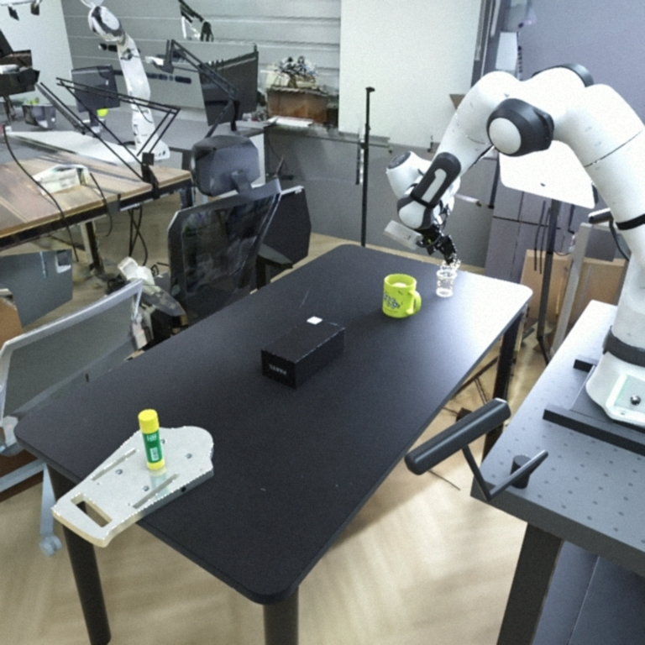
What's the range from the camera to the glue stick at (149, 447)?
1.01 m.

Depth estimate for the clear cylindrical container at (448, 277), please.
1.68 m.

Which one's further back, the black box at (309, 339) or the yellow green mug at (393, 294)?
The yellow green mug.

